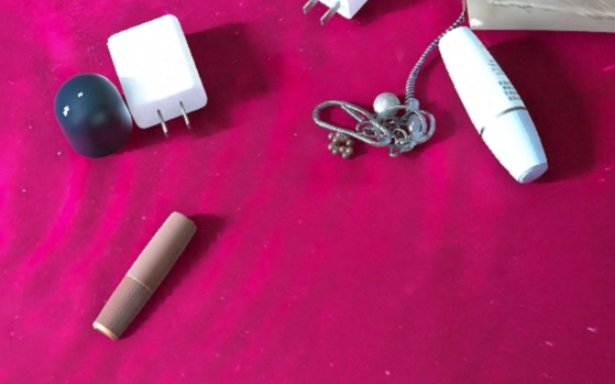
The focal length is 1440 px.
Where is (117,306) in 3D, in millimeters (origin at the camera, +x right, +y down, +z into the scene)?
(-96, 58, 727)

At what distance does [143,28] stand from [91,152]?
0.242ft

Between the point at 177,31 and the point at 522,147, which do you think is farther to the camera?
the point at 177,31

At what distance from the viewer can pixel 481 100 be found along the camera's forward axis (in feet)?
2.429

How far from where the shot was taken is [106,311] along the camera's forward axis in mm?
727

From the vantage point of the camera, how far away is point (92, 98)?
2.465ft

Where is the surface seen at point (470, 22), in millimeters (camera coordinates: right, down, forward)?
(88, -92, 781)

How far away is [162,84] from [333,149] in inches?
3.86

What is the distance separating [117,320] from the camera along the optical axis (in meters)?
0.726

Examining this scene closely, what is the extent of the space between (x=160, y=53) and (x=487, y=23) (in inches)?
7.00

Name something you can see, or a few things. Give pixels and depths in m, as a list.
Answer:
- dark blue domed capsule (92, 102): 0.751 m
- large white charger (160, 44): 0.779 m
- brown cylinder tube (136, 283): 0.731 m

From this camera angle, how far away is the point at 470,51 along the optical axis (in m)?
0.752

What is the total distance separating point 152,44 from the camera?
78.0 centimetres

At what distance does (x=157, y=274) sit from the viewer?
2.413 feet

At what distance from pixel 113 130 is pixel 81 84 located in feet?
0.100

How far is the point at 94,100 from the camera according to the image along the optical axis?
751mm
